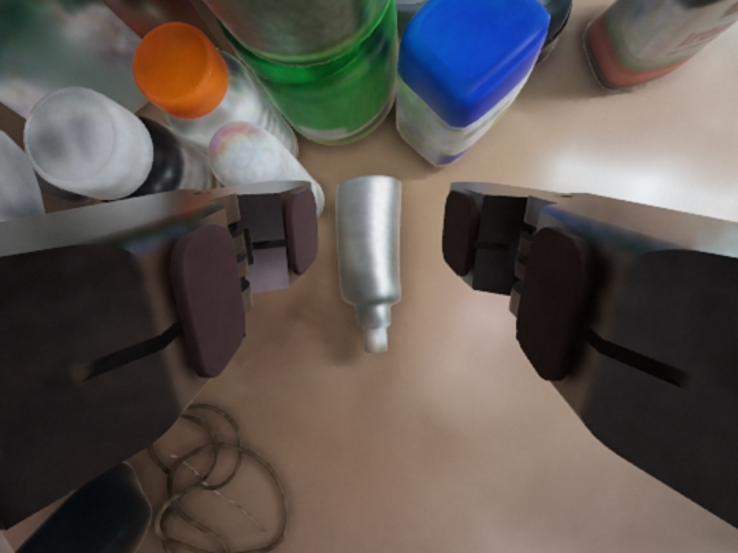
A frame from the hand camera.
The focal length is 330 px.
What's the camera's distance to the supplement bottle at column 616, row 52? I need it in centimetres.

21 cm

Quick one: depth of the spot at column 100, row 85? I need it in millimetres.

245 mm

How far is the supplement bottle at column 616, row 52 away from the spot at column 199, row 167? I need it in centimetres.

27 cm

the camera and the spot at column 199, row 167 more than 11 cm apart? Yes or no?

Yes

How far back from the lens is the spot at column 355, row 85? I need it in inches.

7 in

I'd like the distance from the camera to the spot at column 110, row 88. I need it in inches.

10 in

